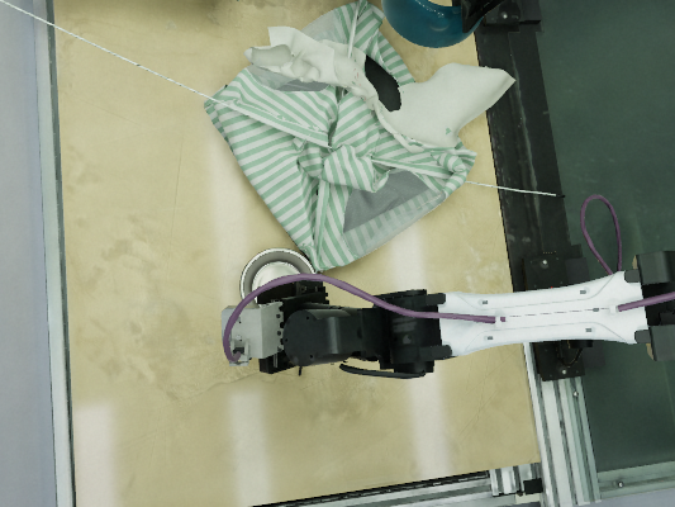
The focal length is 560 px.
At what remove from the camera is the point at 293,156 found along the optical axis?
0.861 meters

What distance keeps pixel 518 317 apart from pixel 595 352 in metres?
0.481

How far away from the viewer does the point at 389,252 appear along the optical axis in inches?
35.99

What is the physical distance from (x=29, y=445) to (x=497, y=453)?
0.677 metres

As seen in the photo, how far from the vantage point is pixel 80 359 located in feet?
2.725

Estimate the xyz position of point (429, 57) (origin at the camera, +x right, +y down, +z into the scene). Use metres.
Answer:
(0.162, -0.342, 0.978)

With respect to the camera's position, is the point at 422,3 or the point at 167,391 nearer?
the point at 422,3

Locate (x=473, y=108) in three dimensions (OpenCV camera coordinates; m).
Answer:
(0.231, -0.247, 0.950)

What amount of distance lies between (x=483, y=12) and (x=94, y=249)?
0.660m

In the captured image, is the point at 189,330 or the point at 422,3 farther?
the point at 189,330

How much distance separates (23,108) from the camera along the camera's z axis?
2.757ft

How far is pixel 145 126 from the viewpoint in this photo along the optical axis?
0.897 metres

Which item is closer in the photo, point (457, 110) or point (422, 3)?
point (422, 3)

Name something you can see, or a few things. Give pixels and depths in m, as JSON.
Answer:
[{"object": "green striped cloth", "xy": [375, 156], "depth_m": 0.908}, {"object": "teal pet bowl stand", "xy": [417, 22], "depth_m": 0.769}]

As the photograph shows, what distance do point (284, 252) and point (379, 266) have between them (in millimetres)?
159

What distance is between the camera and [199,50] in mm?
928

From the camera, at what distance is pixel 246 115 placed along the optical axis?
851 mm

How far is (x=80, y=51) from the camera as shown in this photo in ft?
2.960
